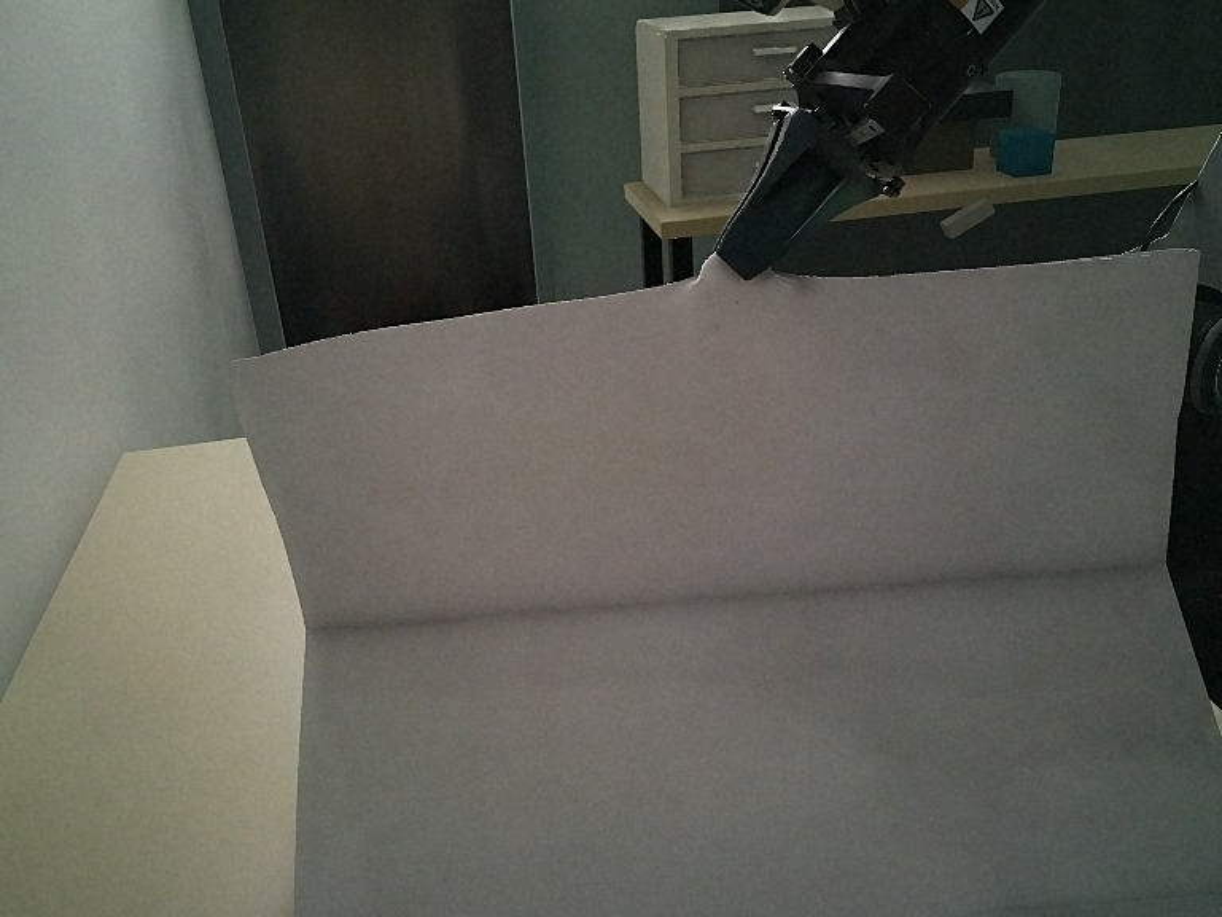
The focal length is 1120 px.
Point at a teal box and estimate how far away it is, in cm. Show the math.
Position in the image: (1031, 161)
Edges: (998, 152), (1052, 152)
Span in the image = 1052 - 998 = 54 px
True span ~ 7.8 cm
Depth = focal length * true span / span in the image = 1120 * 7.8 / 54 = 161.8 cm
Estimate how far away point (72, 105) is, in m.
1.02
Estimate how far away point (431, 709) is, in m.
0.57
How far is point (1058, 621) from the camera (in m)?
0.58
